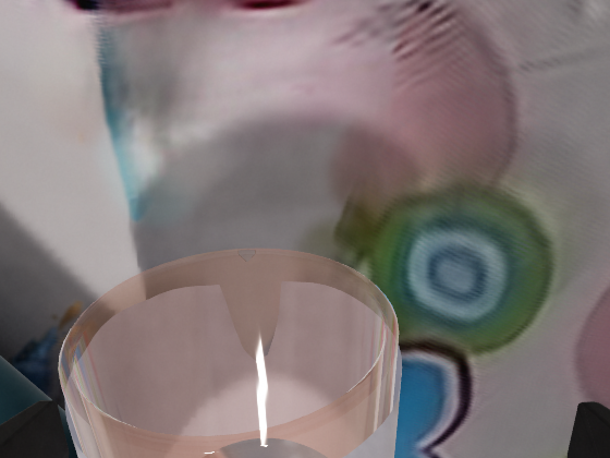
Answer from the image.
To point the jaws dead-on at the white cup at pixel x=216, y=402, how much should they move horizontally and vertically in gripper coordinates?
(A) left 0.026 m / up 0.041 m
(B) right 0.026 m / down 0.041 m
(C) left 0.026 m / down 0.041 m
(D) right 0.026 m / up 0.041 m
C
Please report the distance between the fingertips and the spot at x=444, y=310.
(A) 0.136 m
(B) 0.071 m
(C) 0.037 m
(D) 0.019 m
B
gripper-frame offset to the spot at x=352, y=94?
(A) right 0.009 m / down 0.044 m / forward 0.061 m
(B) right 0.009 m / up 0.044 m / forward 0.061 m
B
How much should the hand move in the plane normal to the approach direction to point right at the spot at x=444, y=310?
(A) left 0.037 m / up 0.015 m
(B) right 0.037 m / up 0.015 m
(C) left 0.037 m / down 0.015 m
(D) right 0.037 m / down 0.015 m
D
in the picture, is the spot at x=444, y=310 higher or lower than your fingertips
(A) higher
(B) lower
A
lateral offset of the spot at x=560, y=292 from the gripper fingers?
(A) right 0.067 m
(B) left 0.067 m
A
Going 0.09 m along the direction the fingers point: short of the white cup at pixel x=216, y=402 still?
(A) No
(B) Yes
A
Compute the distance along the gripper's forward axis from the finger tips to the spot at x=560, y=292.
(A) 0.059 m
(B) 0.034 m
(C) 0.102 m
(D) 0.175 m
A
